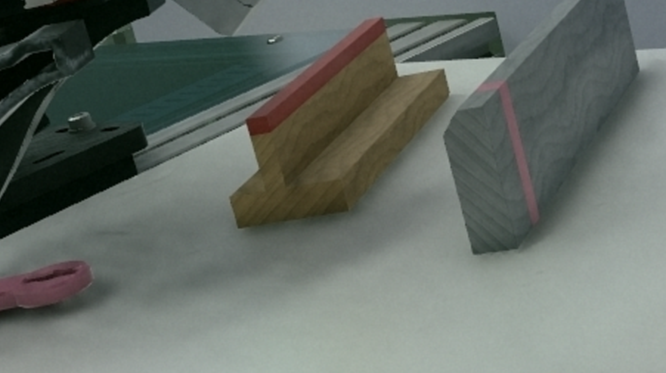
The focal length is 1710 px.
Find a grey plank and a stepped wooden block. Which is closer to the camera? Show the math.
Grey plank: at (507, 196), depth ≈ 49.0 cm
Stepped wooden block: at (306, 171), depth ≈ 59.4 cm
Compare the depths: 49.0 < 59.4
Closer: grey plank
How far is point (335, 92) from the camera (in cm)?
63.7
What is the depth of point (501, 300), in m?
0.46
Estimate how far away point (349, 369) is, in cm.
43.8
